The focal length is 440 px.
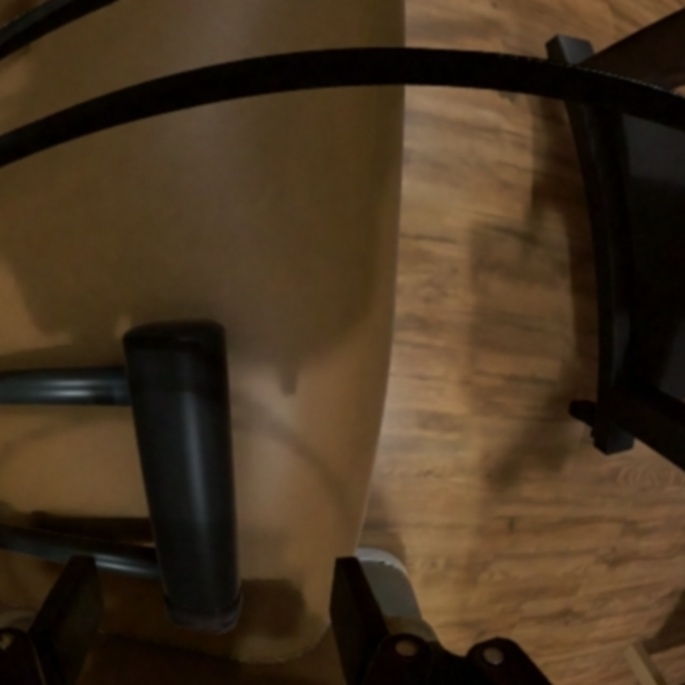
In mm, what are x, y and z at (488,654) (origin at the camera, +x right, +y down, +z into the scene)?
(34, 59, 69)

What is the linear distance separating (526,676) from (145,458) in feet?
0.497

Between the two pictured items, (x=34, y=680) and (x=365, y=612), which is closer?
(x=34, y=680)

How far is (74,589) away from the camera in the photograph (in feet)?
0.257

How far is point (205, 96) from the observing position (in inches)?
1.64

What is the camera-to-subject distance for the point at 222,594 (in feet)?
0.572

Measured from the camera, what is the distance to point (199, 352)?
0.487 feet

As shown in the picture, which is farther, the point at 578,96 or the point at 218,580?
the point at 218,580

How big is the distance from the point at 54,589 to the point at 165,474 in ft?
0.264

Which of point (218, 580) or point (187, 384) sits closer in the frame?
point (187, 384)

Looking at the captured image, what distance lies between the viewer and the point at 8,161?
0.044 m

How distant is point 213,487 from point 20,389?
98 mm

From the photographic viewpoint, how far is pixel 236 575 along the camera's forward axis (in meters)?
0.183

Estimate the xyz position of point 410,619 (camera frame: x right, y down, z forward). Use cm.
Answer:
(1.9, 6.3, 8.8)

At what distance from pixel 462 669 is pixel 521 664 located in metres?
0.012

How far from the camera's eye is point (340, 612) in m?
0.100

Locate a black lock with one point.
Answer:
(168,355)

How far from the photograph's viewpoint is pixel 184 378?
14.8 cm
